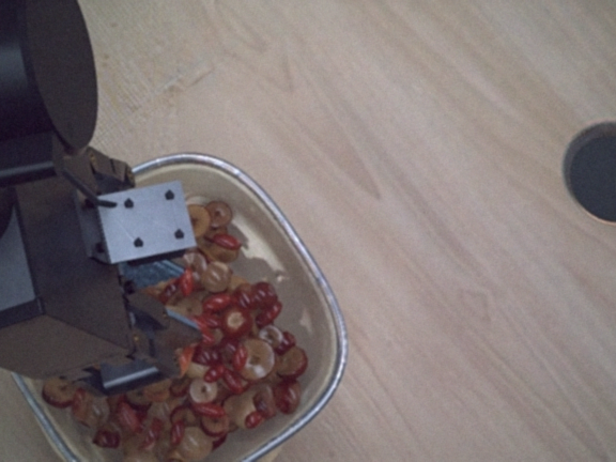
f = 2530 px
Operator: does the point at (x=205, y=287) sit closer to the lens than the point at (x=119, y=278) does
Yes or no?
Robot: no
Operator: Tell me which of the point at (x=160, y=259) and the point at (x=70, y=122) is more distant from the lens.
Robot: the point at (x=160, y=259)
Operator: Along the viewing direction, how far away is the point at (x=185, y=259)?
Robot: 115.7 cm
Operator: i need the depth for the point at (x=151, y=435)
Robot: 114.2 cm
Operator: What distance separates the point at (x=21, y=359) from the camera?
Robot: 93.0 cm
